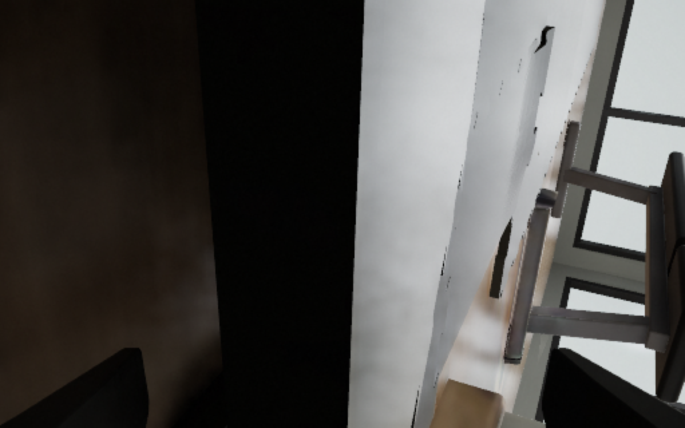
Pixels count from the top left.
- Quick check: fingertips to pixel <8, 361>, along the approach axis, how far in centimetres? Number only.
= 3.2
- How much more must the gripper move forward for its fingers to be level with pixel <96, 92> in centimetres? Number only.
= 6.9
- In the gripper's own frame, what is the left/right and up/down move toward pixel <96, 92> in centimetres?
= 6.2 to the left; 3.3 up
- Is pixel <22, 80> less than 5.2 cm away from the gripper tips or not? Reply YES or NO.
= NO.
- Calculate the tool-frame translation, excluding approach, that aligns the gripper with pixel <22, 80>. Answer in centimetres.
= 7.0 to the left; 4.1 up
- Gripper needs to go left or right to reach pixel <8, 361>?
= left
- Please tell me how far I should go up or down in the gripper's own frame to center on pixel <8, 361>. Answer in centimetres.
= 2.2 down
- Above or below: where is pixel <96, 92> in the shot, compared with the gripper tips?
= Above.
